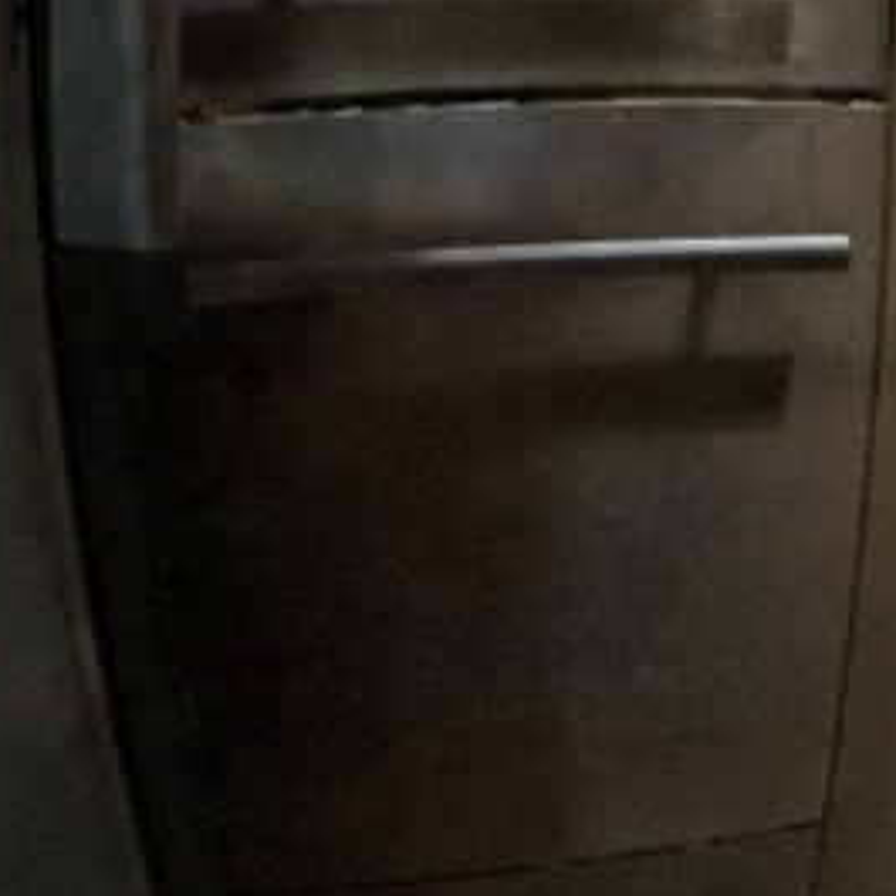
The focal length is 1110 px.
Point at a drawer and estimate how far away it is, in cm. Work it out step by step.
Pixel: (590, 562)
Opposite edges: (162, 510), (865, 463)
Span in the image = sqrt((865 - 162)^2 + (510 - 463)^2) = 705 px
Actual span ≈ 24.8 cm
Distance = focal length * actual span / span in the image = 1110 * 24.8 / 705 = 39.0 cm
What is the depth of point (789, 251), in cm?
33.1
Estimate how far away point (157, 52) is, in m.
0.090
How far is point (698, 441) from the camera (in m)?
0.379
